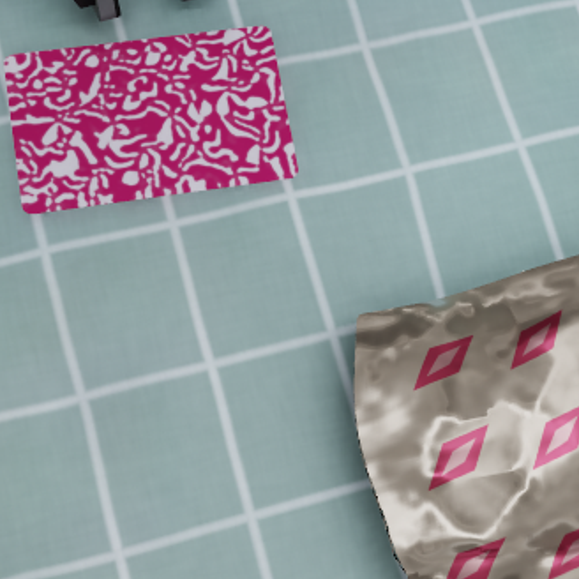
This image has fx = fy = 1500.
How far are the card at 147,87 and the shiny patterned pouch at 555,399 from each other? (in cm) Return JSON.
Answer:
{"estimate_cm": 16.7}
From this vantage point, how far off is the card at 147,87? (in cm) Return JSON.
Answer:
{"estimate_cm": 48.2}
